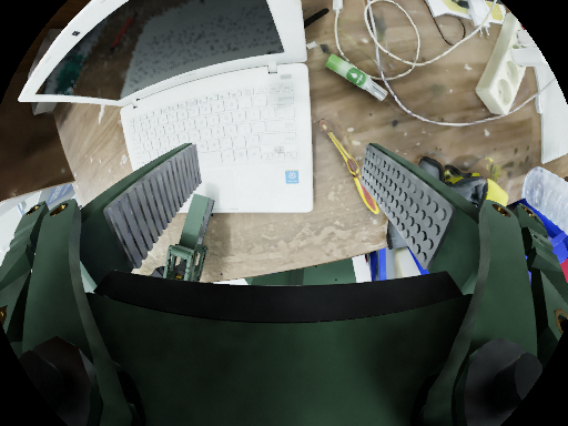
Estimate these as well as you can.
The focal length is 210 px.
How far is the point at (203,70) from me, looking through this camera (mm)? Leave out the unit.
199
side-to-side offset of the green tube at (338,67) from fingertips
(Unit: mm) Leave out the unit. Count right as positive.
68
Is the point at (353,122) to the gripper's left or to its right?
right
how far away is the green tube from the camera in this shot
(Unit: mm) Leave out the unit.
201
